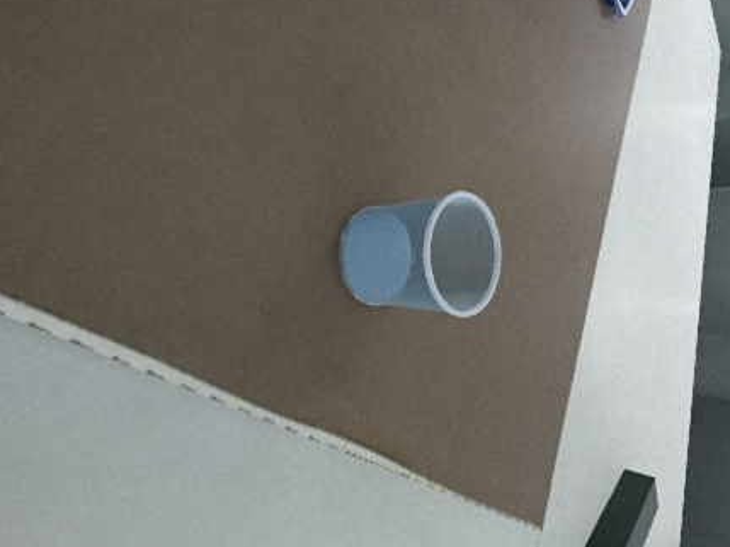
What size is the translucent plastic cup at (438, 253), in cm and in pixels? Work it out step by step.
Actual size ≈ 12.7 cm
Edge pixels: (338, 253), (500, 253)
Size in the image = 500 − 338 = 162 px
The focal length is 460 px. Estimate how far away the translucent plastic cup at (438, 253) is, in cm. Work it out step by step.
Distance = focal length × actual size / size in the image = 460 × 12.7 / 162 = 36.1 cm
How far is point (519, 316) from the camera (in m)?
0.57
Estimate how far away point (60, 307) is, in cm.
22.7
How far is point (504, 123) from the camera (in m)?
0.56
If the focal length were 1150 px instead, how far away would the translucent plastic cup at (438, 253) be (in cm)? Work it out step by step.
Distance = focal length × actual size / size in the image = 1150 × 12.7 / 162 = 90.2 cm
